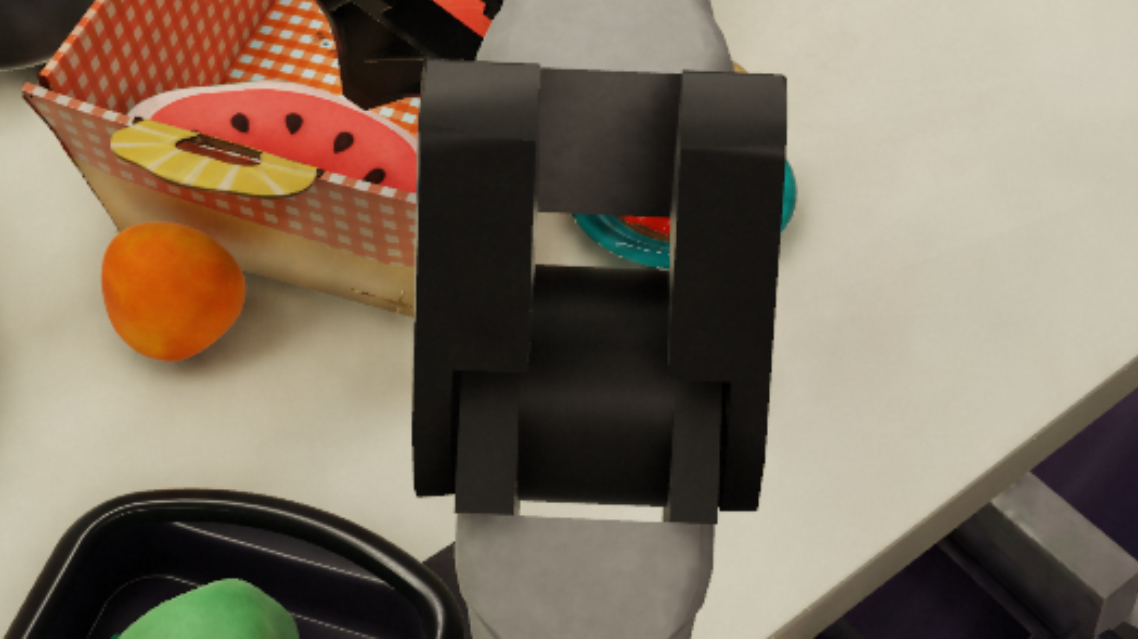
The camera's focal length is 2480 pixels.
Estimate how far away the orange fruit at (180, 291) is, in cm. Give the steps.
Physical size ≈ 5.7 cm
Edges: (101, 291), (244, 291)
Apparent size = 244 − 101 = 143 px
Distance from the camera = focal length × physical size ÷ apparent size = 2480 × 5.7 ÷ 143 = 98.9 cm
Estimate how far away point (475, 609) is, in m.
0.619
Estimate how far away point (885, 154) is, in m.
1.100
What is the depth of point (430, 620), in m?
0.878
